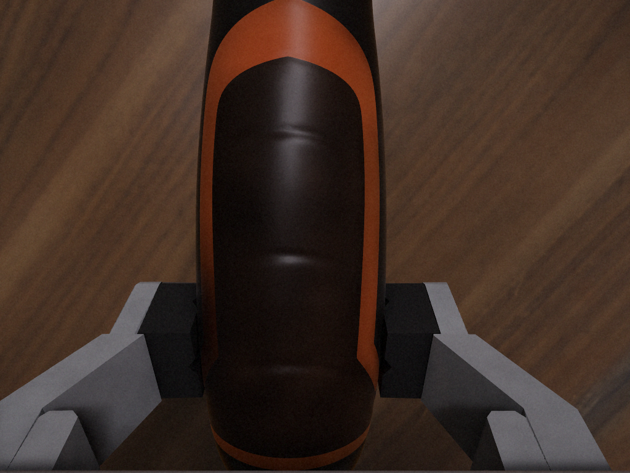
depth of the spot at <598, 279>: 21 centimeters
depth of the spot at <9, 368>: 22 centimeters
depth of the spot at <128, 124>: 19 centimeters
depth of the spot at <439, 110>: 19 centimeters
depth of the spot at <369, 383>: 8 centimeters
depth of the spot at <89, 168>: 20 centimeters
